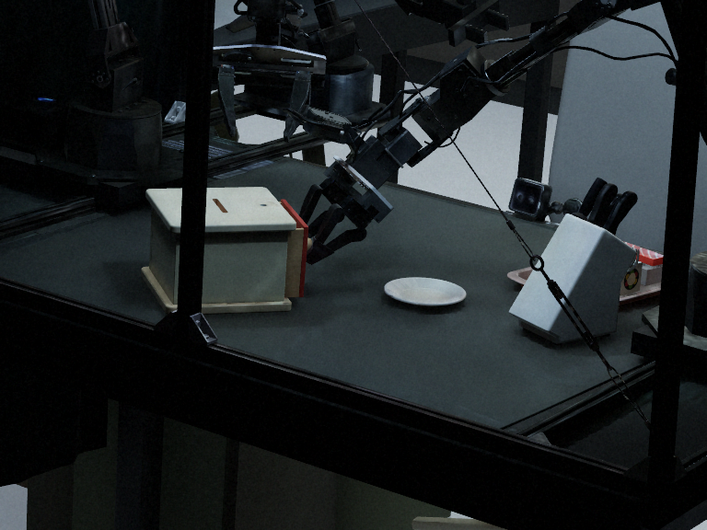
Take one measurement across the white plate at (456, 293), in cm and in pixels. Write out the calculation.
Physical size ≈ 10.0 cm
Edge pixels: (383, 288), (466, 295)
Size in the image = √((466 - 383)² + (295 - 288)²) = 83 px
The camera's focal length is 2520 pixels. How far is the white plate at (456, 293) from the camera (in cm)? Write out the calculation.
Depth = focal length × physical size / size in the image = 2520 × 10.0 / 83 = 303.6 cm
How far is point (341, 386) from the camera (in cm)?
270.3
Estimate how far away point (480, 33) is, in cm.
360.1
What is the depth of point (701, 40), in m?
2.38
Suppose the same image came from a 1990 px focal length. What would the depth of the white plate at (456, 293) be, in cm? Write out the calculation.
Depth = focal length × physical size / size in the image = 1990 × 10.0 / 83 = 239.8 cm
